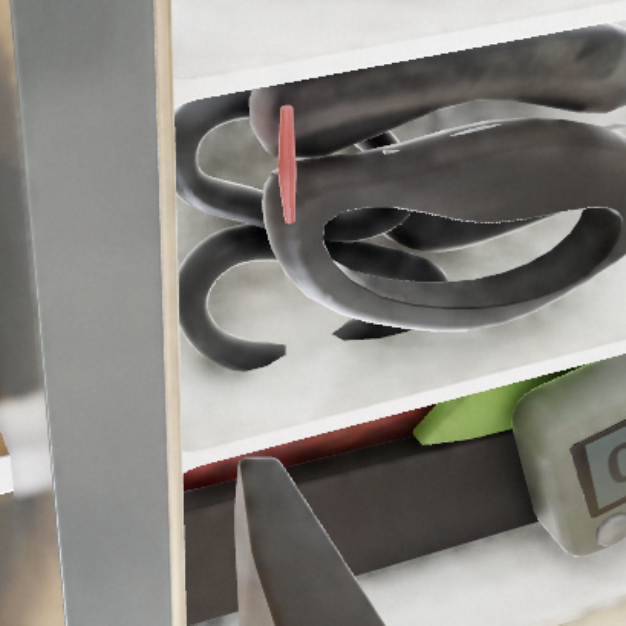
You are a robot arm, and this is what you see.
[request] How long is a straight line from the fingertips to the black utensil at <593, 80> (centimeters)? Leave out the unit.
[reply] 20.0
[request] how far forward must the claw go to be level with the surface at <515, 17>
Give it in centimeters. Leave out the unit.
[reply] 14.5
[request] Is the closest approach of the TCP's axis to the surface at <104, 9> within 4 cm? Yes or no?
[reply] Yes.
